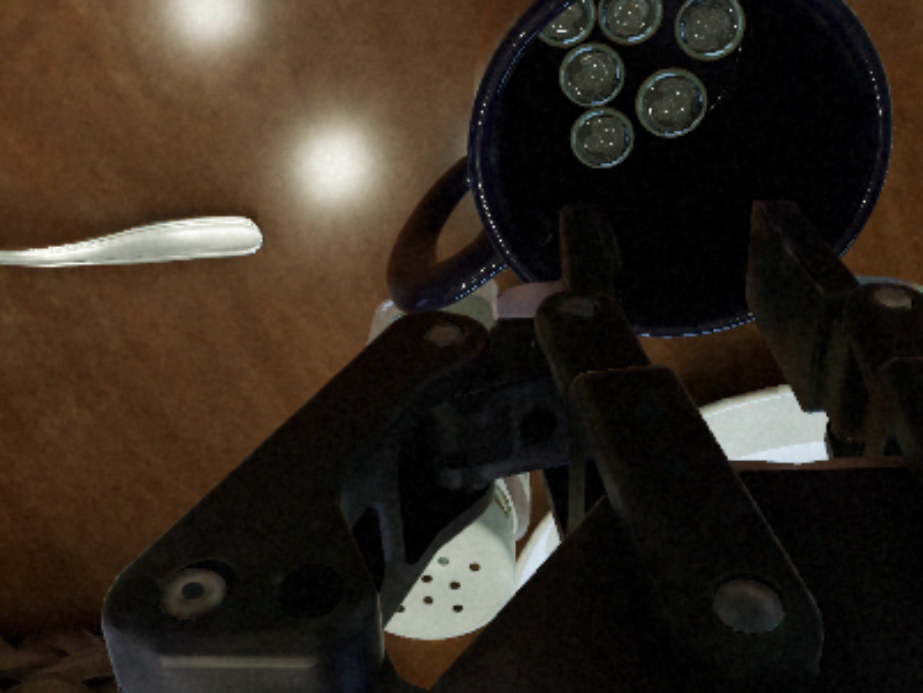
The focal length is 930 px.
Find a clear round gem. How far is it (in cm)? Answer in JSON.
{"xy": [705, 21], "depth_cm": 24.8}
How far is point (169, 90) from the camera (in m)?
0.271
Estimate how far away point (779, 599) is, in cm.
7.3
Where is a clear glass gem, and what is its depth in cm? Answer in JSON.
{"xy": [581, 67], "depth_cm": 25.3}
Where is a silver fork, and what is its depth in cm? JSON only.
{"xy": [192, 235], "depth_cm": 28.5}
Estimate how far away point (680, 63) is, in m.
0.261
